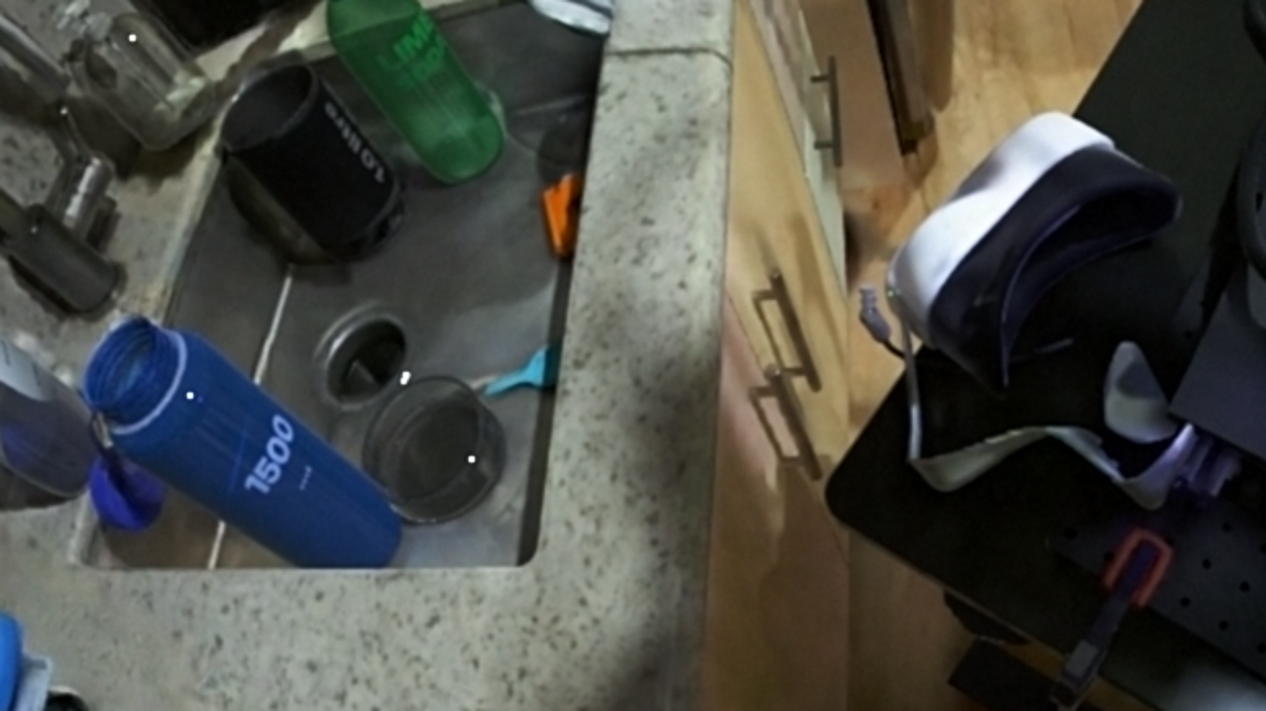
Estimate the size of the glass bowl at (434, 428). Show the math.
Physical span ≈ 10.6 cm
Edges: (384, 500), (483, 401)
Span in pixels = sqrt((483 - 384)^2 + (500 - 401)^2) = 140 px
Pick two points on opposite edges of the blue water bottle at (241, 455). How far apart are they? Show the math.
Physical span ≈ 8.9 cm
Edges: (199, 507), (283, 406)
Span in pixels = sqrt((283 - 199)^2 + (507 - 406)^2) = 131 px
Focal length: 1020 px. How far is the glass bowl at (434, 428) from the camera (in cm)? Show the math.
Depth = focal length * physical span / span in pixels = 1020 * 10.6 / 140 = 77.2 cm
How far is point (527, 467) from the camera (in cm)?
77.8
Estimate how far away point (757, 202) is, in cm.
89.9
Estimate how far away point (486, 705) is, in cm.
52.4
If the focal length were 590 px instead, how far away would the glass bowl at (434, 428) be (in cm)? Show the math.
Depth = focal length * physical span / span in pixels = 590 * 10.6 / 140 = 44.7 cm
